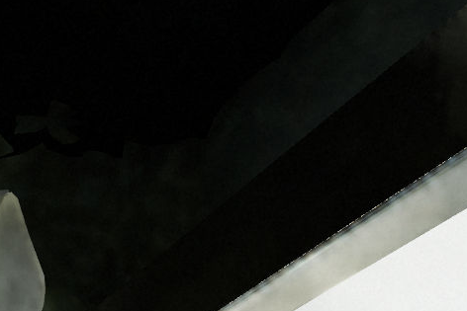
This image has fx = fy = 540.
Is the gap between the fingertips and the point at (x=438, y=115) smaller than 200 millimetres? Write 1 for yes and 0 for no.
1
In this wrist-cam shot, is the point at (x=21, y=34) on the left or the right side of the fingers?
The point at (x=21, y=34)? left.
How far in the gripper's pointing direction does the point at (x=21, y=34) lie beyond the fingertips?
Still 0.361 metres.
